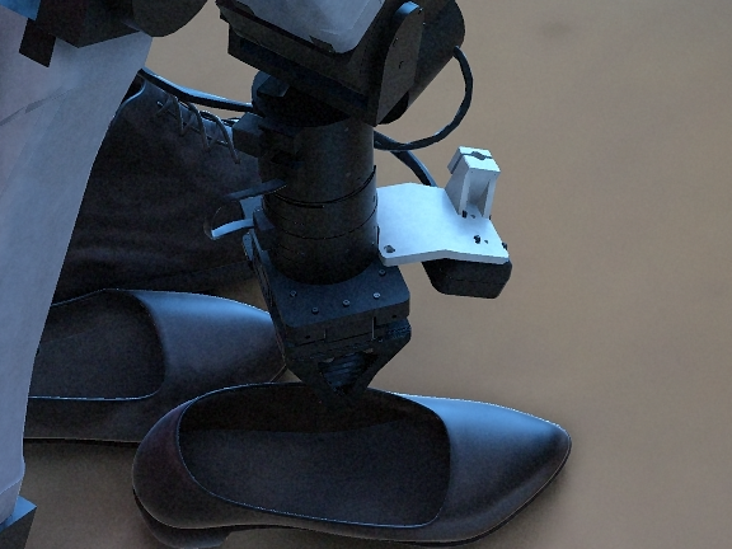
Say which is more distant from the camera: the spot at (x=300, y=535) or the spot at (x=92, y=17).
spot at (x=300, y=535)
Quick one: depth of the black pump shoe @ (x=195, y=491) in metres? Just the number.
0.841
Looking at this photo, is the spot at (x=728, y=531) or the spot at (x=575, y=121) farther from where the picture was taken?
spot at (x=575, y=121)
